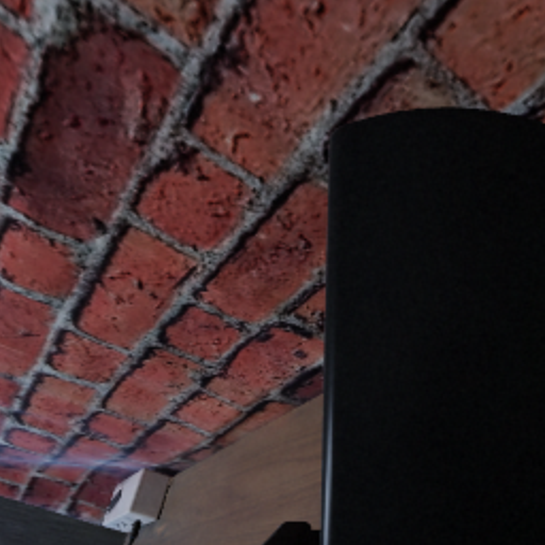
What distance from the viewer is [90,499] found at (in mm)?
1103

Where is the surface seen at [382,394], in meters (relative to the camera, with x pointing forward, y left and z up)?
(0.057, -0.011, -0.012)

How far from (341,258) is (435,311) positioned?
11mm

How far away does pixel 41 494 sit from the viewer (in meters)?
1.10

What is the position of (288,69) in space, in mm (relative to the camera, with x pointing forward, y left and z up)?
(364, -15, 103)

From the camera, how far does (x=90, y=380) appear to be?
0.71 meters

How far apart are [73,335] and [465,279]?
2.029 ft

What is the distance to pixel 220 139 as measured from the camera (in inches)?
16.23

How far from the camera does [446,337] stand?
0.06 meters

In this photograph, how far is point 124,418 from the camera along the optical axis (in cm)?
77.5

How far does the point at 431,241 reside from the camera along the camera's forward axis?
60 millimetres

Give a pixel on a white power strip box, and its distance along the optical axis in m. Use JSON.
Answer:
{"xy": [141, 505], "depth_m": 0.896}

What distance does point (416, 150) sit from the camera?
0.06 m

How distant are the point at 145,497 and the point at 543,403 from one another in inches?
37.05
